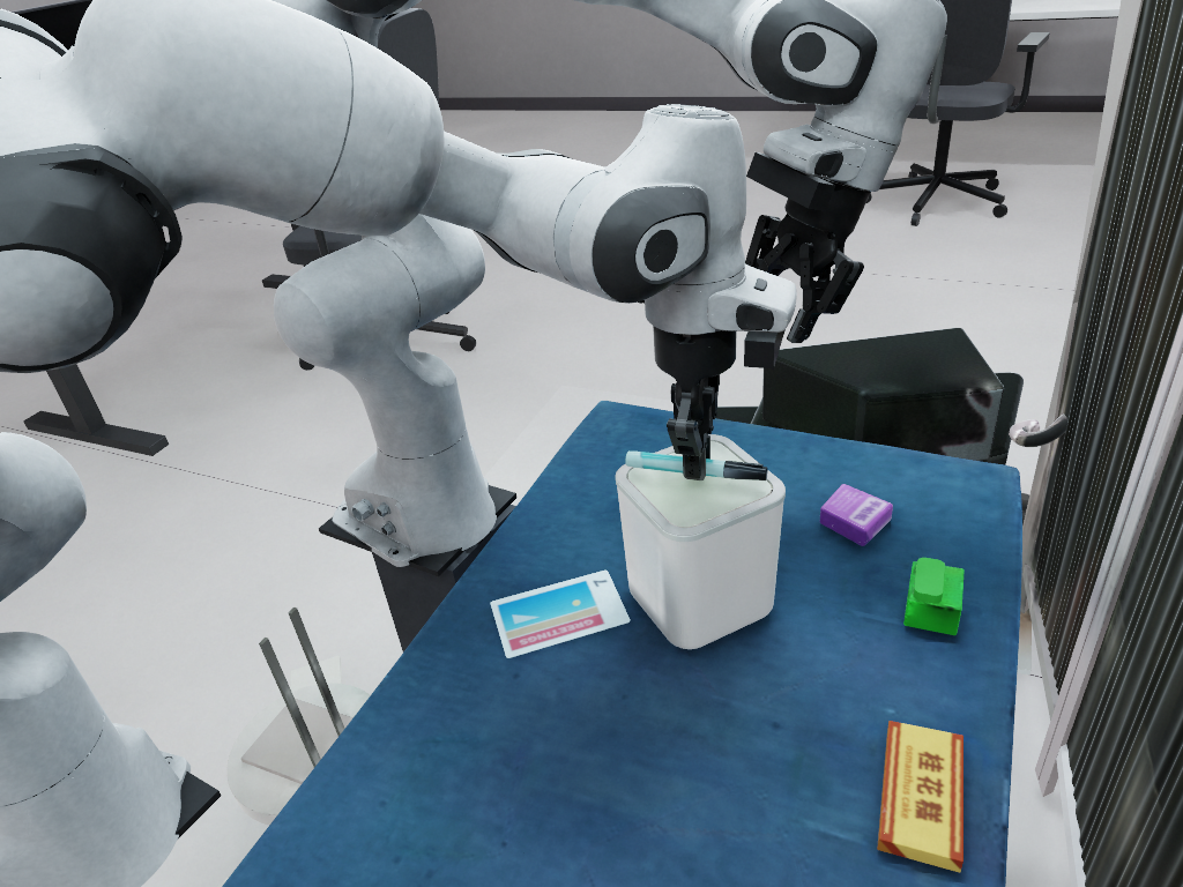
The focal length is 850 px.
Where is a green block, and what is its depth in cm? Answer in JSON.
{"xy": [937, 590], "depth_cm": 87.1}
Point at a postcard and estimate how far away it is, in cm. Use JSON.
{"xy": [594, 606], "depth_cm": 96.4}
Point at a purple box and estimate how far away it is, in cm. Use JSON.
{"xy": [856, 523], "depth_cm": 100.2}
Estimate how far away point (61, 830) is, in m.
0.68
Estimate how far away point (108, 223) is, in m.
0.38
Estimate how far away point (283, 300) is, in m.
0.85
